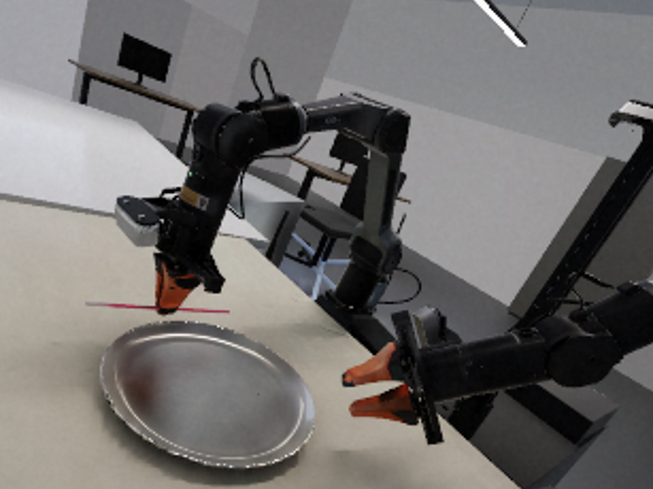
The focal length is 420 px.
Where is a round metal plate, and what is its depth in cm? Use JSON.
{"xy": [232, 409], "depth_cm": 49.6}
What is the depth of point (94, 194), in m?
0.965
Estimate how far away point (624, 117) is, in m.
0.582
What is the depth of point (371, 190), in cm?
73.5
